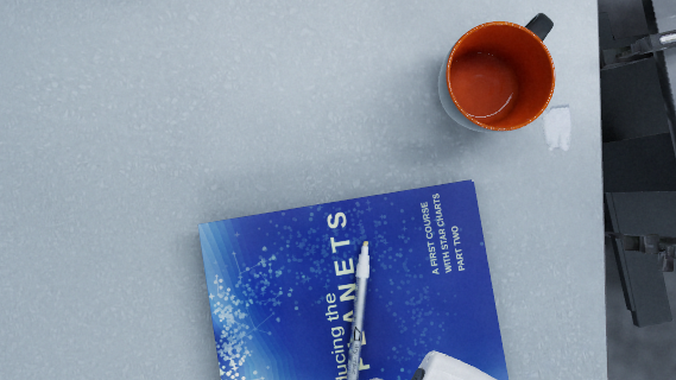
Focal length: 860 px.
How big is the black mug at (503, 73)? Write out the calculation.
Actual span ≈ 9.2 cm
Edges: (438, 76), (554, 71)
Span in pixels = √((554 − 438)² + (76 − 71)²) = 116 px
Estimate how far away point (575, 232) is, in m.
0.76
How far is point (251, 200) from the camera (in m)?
0.75
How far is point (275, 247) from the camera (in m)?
0.71
